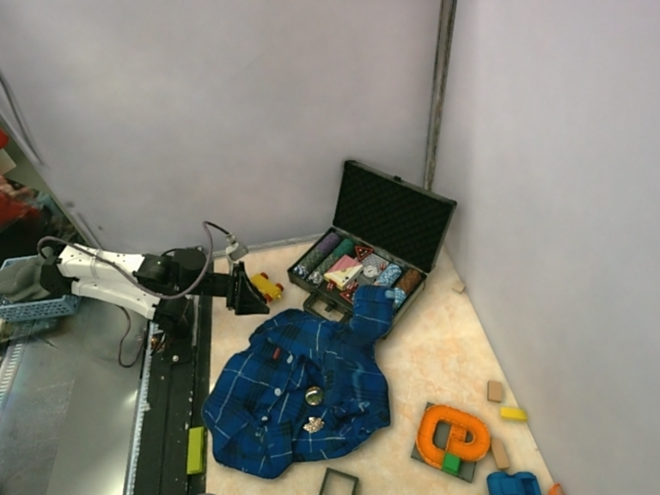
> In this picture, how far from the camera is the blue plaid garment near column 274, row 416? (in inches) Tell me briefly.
Its depth is about 38.3 in.
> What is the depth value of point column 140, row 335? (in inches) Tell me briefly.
Somewhere near 46.7 in.
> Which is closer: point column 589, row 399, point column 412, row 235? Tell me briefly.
The closer one is point column 589, row 399.
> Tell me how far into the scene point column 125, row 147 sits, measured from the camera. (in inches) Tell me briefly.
Approximately 42.9 in.
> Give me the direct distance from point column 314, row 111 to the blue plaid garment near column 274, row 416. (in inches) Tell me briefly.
About 29.3 in apart.
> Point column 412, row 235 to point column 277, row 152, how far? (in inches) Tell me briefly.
roughly 17.0 in
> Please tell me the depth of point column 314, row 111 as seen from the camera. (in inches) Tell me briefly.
Around 43.3 in.
